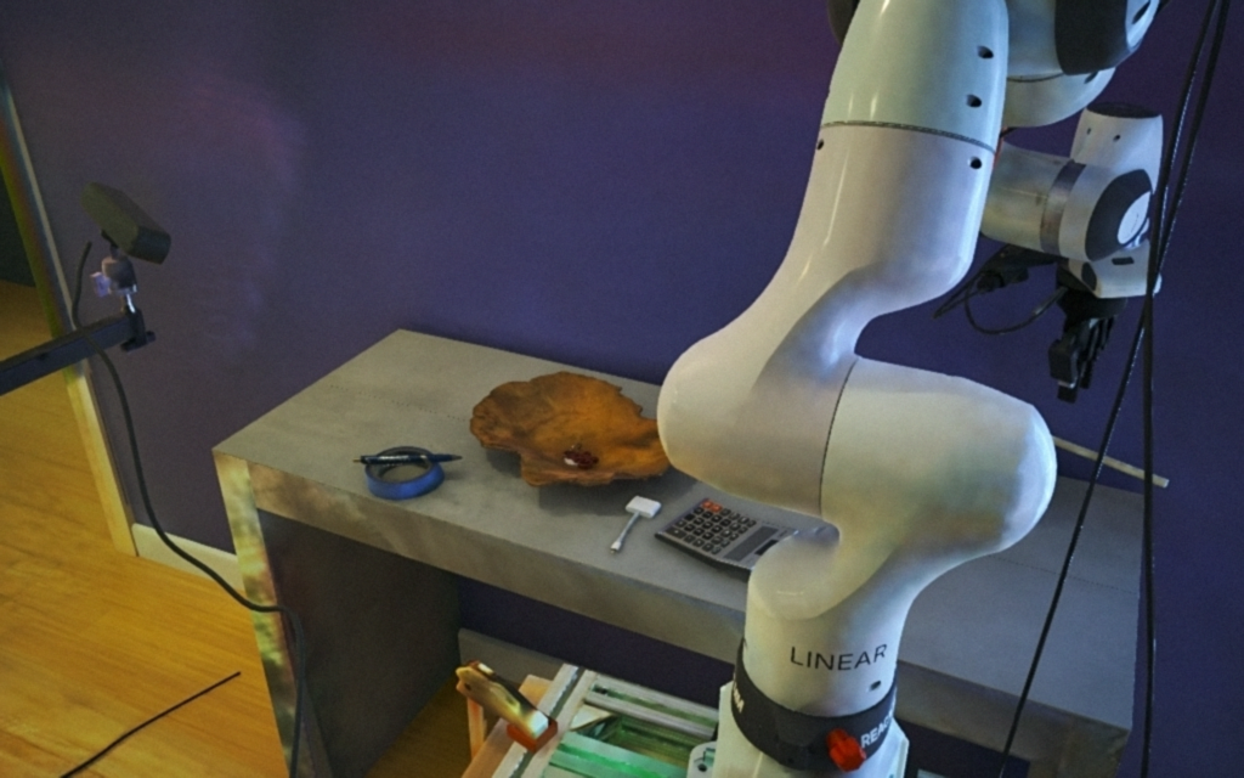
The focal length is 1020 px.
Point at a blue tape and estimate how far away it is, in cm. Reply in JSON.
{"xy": [380, 486], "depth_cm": 133.7}
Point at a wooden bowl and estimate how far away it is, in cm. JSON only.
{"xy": [515, 427], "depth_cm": 145.0}
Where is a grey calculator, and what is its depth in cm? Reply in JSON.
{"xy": [706, 540], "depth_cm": 123.9}
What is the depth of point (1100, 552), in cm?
124.1
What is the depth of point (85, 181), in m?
1.965
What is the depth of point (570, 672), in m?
0.980
